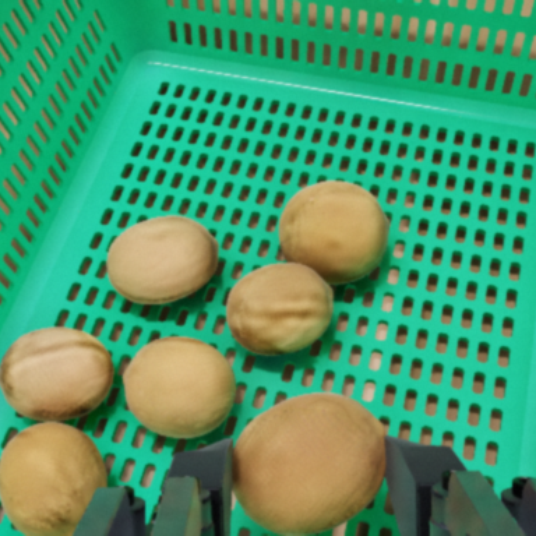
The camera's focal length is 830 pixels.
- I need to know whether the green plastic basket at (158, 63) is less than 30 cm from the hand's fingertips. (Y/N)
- Y
